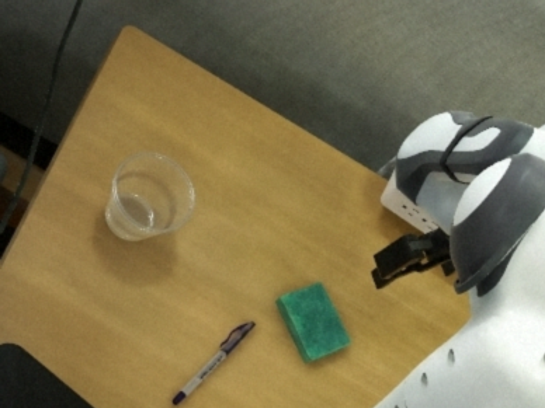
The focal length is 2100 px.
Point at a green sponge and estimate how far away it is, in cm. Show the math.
Pixel: (319, 330)
Edges: (298, 290), (328, 354)
Span in the image = √((328 - 298)² + (354 - 290)²) = 71 px
Real span ≈ 8.2 cm
Distance = focal length × real span / span in the image = 2100 × 8.2 / 71 = 242.5 cm
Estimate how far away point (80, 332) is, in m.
2.29
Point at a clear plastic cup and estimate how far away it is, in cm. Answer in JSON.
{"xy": [125, 226], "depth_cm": 230.6}
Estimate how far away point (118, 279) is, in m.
2.33
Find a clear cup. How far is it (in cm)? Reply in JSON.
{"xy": [153, 188], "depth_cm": 236.4}
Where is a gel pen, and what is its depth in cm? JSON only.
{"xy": [218, 355], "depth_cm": 235.2}
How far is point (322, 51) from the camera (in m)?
2.55
